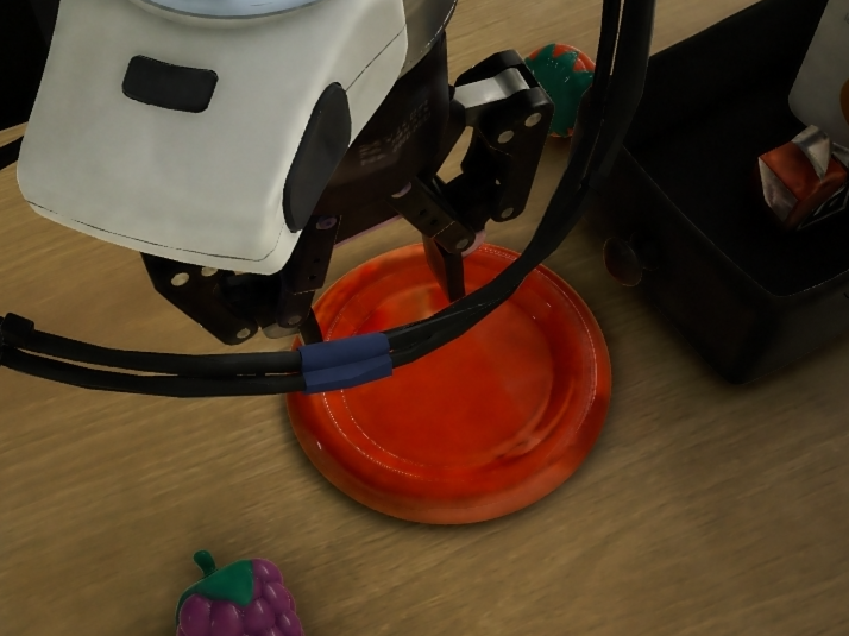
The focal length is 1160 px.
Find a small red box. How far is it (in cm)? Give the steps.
Location: (787, 188)
Edges: (783, 144), (827, 216)
Apparent span = √((827 − 783)² + (216 − 144)²) = 84 px
Actual span ≈ 3.9 cm
Depth = focal length × actual span ÷ apparent span = 1160 × 3.9 ÷ 84 = 53.9 cm
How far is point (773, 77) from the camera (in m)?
0.597
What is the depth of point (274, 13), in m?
0.246
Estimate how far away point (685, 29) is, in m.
0.624
